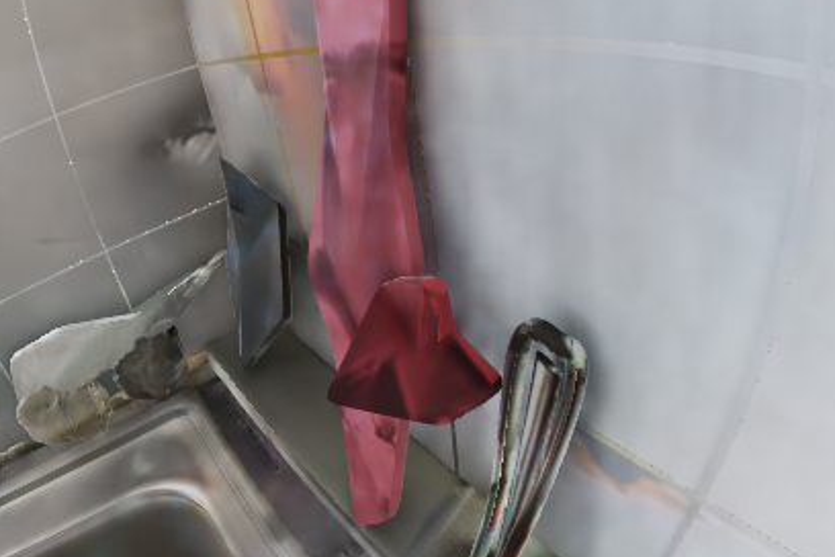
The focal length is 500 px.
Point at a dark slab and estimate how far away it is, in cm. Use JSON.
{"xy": [250, 207], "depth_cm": 37.3}
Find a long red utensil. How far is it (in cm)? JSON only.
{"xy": [393, 310], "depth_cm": 19.9}
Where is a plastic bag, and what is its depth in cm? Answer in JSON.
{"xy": [89, 340], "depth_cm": 40.3}
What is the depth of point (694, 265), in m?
0.117
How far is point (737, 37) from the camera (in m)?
0.082
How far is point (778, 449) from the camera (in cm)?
10.6
